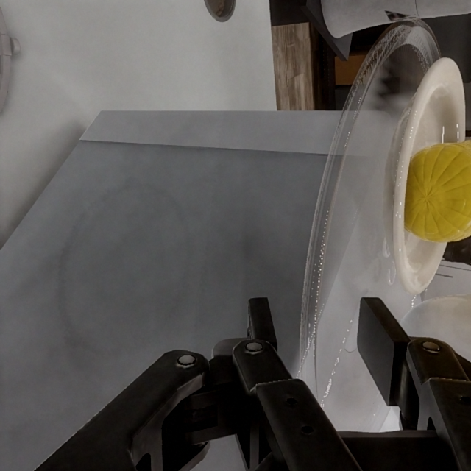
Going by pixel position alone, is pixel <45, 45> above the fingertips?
yes
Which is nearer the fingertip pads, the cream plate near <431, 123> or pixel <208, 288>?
pixel <208, 288>
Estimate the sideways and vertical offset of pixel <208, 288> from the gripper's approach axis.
4.2 cm left, then 1.0 cm down
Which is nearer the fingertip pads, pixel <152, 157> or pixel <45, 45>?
pixel <152, 157>
